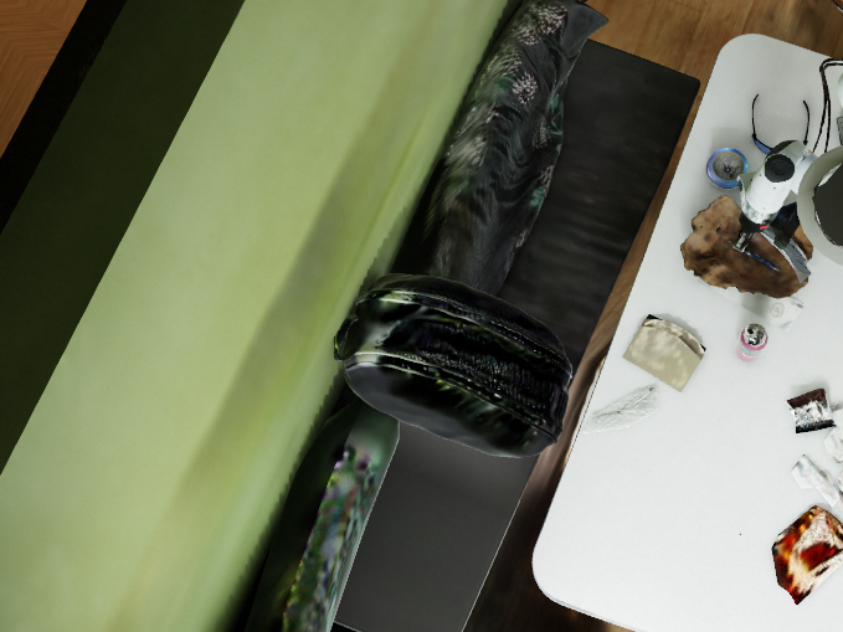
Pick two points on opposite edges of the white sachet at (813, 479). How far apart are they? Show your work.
Actual size ~ 12.6 cm
Endpoints: (795, 464), (837, 500)
Apparent size = sqrt((837 - 795)**2 + (500 - 464)**2) = 55 px
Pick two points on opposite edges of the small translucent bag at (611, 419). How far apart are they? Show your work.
Actual size ~ 19.7 cm
Endpoints: (584, 434), (657, 394)
Apparent size = sqrt((657 - 584)**2 + (434 - 394)**2) = 83 px
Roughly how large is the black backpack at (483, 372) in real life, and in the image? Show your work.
Actual size ~ 57.7 cm
Endpoints: (345, 318), (567, 405)
Apparent size = sqrt((567 - 345)**2 + (405 - 318)**2) = 238 px
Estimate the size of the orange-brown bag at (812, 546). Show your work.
Actual size ~ 20.2 cm
Endpoints: (777, 580), (840, 520)
Apparent size = sqrt((840 - 777)**2 + (580 - 520)**2) = 87 px
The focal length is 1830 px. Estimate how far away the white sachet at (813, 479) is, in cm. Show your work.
Depth = focal length * actual size / apparent size = 1830 * 12.6 / 55 = 419.2 cm
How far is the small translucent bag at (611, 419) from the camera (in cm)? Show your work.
Depth = focal length * actual size / apparent size = 1830 * 19.7 / 83 = 434.3 cm
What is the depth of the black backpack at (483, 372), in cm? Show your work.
Depth = focal length * actual size / apparent size = 1830 * 57.7 / 238 = 443.7 cm
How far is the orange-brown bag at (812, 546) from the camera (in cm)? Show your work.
Depth = focal length * actual size / apparent size = 1830 * 20.2 / 87 = 424.9 cm
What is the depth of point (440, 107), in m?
4.335
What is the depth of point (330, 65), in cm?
321.4
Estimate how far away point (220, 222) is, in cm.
292.4
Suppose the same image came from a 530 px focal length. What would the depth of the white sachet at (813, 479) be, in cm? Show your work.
Depth = focal length * actual size / apparent size = 530 * 12.6 / 55 = 121.4 cm
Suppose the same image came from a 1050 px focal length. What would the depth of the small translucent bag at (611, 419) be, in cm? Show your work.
Depth = focal length * actual size / apparent size = 1050 * 19.7 / 83 = 249.2 cm
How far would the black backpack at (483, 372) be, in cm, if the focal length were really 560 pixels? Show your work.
Depth = focal length * actual size / apparent size = 560 * 57.7 / 238 = 135.8 cm
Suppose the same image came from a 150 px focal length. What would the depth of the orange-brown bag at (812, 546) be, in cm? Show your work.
Depth = focal length * actual size / apparent size = 150 * 20.2 / 87 = 34.8 cm
